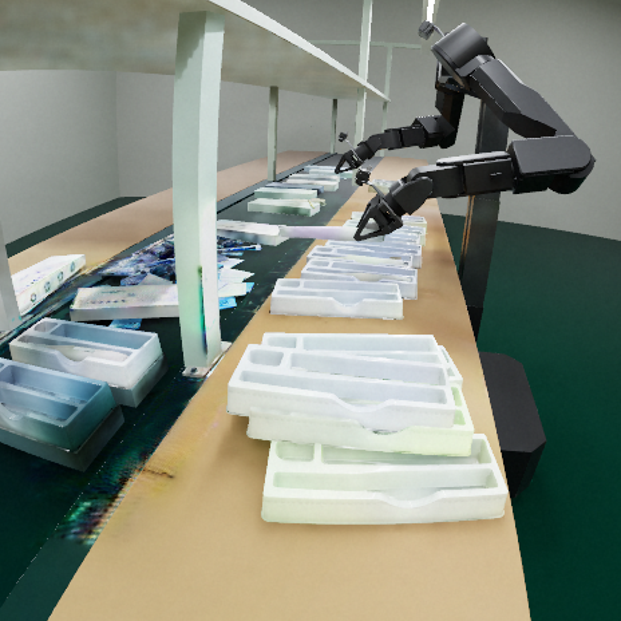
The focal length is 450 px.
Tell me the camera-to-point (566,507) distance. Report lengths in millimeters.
1253 millimeters.

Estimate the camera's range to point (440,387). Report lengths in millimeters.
504 millimeters.

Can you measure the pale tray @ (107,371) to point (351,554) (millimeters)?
416 millimeters.

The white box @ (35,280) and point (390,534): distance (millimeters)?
945 millimeters.

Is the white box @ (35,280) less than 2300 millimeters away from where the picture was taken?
Yes.

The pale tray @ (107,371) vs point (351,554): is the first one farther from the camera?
Yes.

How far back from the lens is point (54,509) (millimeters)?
434 millimeters.

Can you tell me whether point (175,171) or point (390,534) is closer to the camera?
Point (390,534).

